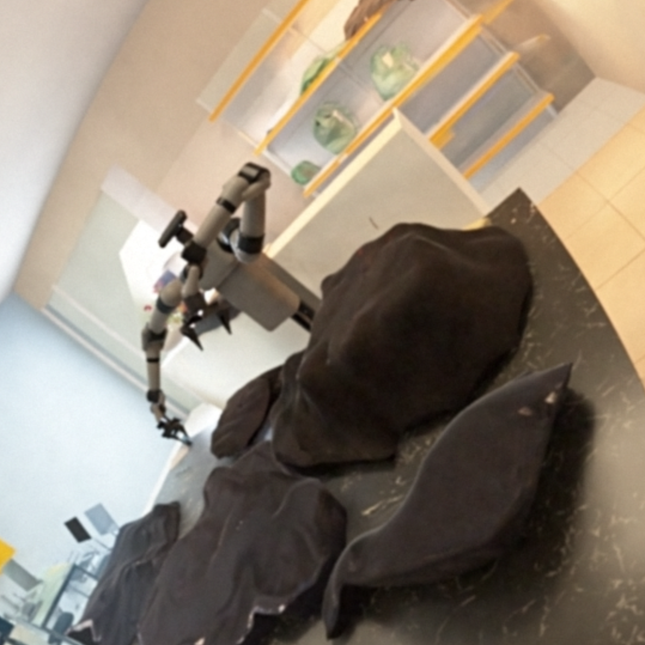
Looking at this photo, what's the depth of the surface at (178, 284)?
Answer:
1.513m
quick check: the surface at (449, 521) or the surface at (277, 484) closer to cam?
Answer:
the surface at (449, 521)
So how far is the surface at (466, 393) from the surface at (449, 521)?
Answer:
0.301m
Camera-wise, the surface at (466, 393) or the surface at (224, 271), which is closer?
Answer:
the surface at (466, 393)
Out of the surface at (527, 470) and the surface at (322, 396), which one is the farther away?
Answer:
the surface at (322, 396)
